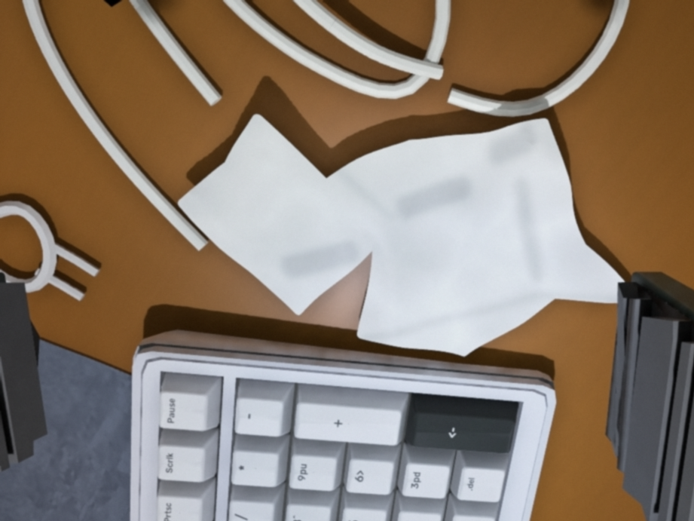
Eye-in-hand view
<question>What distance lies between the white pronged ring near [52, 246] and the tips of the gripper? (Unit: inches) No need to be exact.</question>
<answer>7 inches</answer>
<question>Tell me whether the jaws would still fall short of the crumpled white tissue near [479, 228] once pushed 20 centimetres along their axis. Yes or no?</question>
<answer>No</answer>
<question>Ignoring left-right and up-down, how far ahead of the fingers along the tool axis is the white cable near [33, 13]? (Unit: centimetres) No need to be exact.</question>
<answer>14 centimetres</answer>
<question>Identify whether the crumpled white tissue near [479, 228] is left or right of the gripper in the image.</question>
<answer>Right</answer>
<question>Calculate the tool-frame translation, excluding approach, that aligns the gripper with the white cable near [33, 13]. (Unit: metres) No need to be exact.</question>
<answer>Left by 0.10 metres, up by 0.06 metres</answer>
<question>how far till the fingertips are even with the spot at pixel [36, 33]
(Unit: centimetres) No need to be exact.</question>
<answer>14 centimetres</answer>
